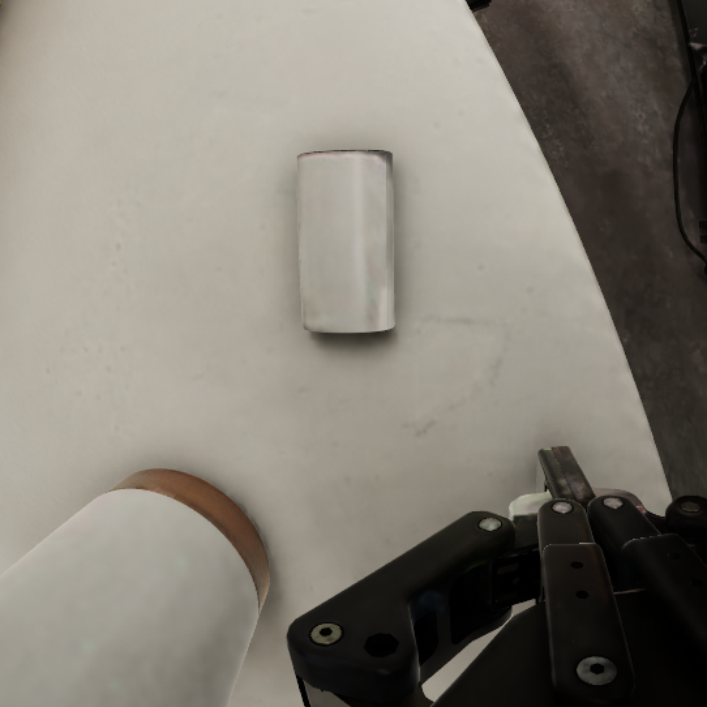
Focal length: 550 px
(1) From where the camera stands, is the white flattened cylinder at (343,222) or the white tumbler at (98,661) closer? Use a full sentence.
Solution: Of the white flattened cylinder at (343,222) and the white tumbler at (98,661), the one in front from the camera's view is the white tumbler.
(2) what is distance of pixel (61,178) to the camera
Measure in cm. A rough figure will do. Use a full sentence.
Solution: Looking through the camera, pixel (61,178) is about 18 cm away.
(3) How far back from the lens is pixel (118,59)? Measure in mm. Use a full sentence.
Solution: From where the picture was taken, pixel (118,59) is about 163 mm away.
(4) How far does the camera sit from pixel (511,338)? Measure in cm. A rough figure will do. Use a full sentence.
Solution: Pixel (511,338) has a depth from the camera of 16 cm.
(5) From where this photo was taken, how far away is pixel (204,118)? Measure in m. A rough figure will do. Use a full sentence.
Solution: Pixel (204,118) lies at roughly 0.16 m from the camera.
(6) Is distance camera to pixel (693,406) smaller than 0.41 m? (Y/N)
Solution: N
